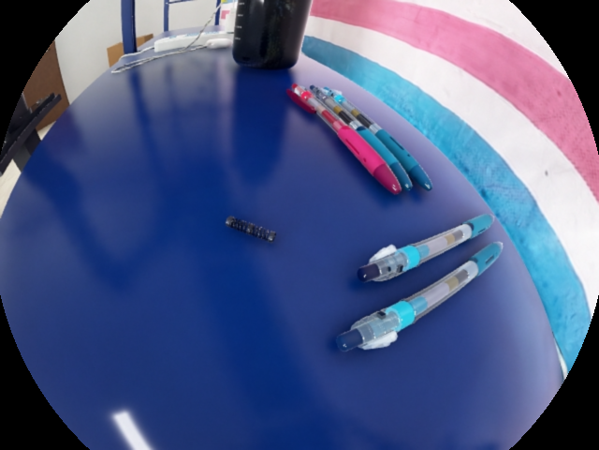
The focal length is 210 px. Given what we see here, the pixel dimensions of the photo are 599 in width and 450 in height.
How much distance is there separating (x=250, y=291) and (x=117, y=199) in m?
0.08

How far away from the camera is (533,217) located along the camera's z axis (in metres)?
0.11

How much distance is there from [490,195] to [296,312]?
0.726 feet

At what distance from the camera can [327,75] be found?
240 millimetres

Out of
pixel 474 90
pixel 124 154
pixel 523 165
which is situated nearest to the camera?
pixel 124 154

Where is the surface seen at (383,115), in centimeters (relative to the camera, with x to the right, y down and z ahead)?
(8.5, -11.1, 18.5)

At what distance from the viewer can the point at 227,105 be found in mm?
138

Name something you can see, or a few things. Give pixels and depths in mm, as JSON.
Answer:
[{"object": "teal pen grip", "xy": [476, 226], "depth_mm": 97}, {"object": "clear pen", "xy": [373, 331], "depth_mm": 56}, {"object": "pink pen grip", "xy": [348, 139], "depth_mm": 121}]

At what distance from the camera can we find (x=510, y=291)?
0.09 meters

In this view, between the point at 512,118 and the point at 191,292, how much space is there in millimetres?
290

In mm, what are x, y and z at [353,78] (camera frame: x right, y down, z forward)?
(100, -272, 319)

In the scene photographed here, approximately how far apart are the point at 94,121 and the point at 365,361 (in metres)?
0.25

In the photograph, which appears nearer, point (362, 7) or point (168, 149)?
point (168, 149)

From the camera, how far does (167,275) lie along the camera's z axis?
0.06 metres

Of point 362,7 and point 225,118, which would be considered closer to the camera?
point 225,118

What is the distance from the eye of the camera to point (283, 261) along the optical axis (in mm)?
76

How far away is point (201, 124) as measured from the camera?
11.8 cm

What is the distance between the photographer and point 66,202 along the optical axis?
0.07 metres
